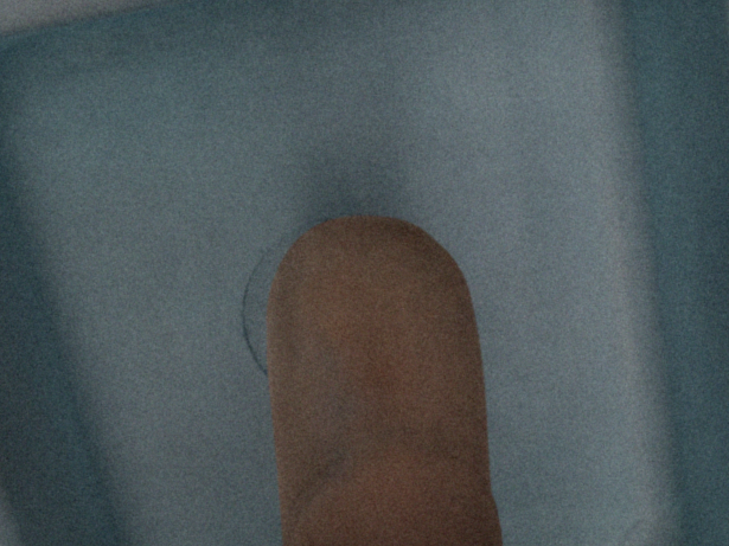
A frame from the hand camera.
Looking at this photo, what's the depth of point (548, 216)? Around 0.248 meters.
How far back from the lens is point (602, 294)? Around 0.257 meters.
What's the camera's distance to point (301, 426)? Around 0.115 meters.
